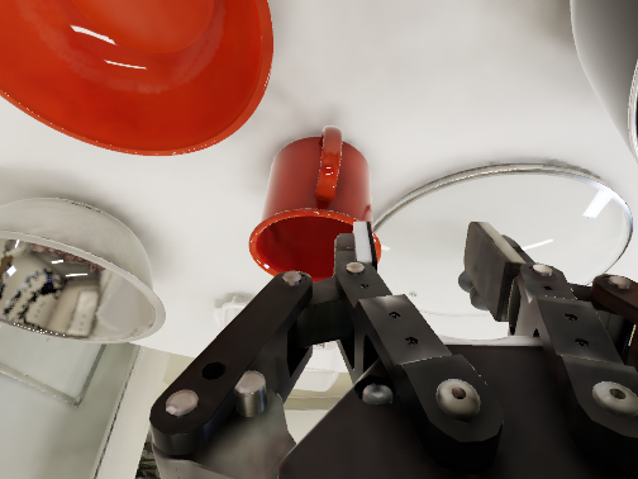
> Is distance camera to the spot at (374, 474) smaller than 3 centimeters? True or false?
False.
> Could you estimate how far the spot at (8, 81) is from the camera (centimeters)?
Looks like 22.7 centimeters.
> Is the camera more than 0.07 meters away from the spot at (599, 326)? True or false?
True.
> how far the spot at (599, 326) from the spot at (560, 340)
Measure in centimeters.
Somewhere around 1.2 centimeters.
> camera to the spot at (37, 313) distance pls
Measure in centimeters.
Estimated at 44.4 centimeters.
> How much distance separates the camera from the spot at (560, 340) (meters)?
About 0.087 meters.
